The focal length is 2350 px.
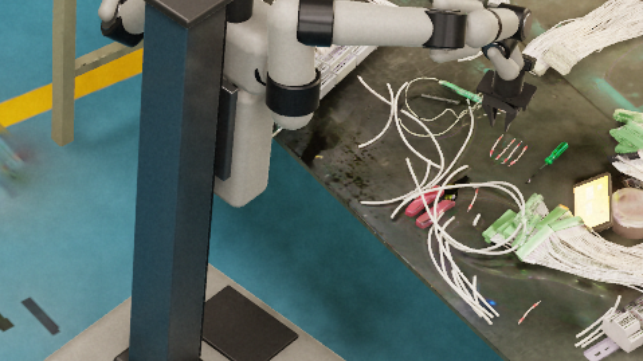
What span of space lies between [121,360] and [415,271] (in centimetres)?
68.0

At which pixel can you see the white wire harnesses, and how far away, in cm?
[545,242], 428.4 cm

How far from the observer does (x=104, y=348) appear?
15.621ft

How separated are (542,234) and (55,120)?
1543mm

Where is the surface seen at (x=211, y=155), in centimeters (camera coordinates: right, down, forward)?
(-19.8, -4.6, 423.8)

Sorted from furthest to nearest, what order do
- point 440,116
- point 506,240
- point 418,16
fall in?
point 440,116, point 506,240, point 418,16

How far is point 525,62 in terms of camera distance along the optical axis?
446.6cm

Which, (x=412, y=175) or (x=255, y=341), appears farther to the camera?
(x=255, y=341)

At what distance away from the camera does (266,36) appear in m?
4.10

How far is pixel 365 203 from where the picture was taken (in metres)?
4.38

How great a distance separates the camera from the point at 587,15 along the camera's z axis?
4806 mm

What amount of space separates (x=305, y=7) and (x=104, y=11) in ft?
2.00

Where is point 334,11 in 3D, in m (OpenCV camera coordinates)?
(0.023, -0.289, 4.010)

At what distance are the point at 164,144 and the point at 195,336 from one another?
549 mm

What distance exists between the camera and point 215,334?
480.4 centimetres

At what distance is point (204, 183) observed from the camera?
427.4 centimetres

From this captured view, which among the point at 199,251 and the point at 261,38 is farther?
the point at 199,251

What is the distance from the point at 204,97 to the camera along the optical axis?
410.9 centimetres
